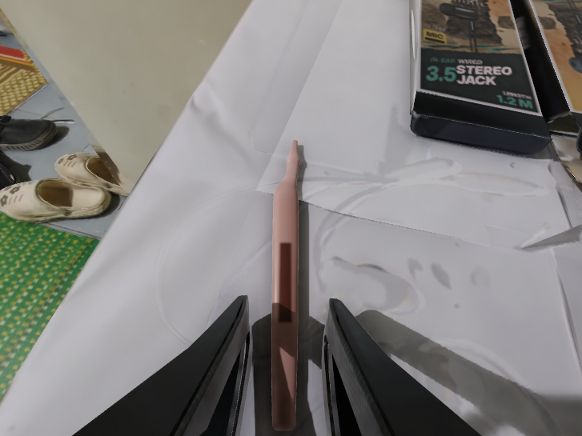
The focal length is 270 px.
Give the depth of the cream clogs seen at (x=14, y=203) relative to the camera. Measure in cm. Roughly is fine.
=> 82
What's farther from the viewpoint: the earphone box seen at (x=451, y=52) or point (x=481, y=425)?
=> earphone box seen at (x=451, y=52)
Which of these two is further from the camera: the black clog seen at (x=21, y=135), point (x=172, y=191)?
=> black clog seen at (x=21, y=135)
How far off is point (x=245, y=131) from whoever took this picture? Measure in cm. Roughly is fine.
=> 16
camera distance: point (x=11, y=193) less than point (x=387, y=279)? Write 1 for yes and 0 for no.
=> 0
